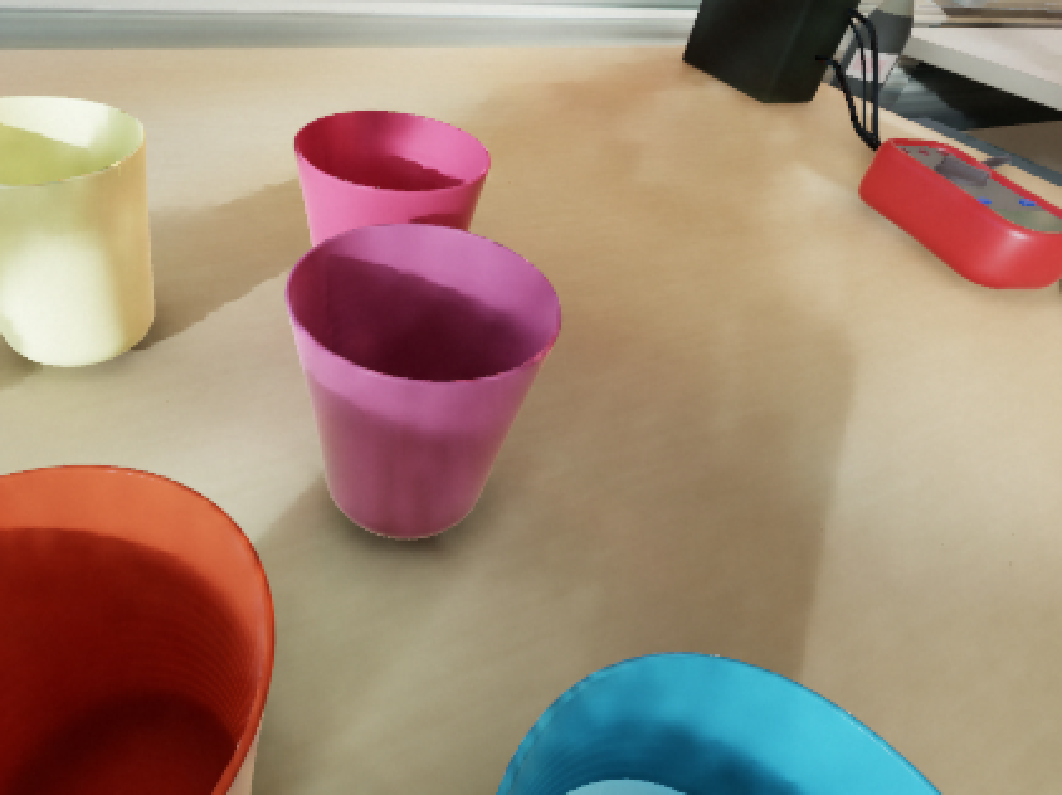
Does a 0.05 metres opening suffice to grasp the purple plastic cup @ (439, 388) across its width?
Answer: no
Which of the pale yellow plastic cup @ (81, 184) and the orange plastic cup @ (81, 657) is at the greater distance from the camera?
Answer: the pale yellow plastic cup
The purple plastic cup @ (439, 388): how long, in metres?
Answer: 0.096 metres
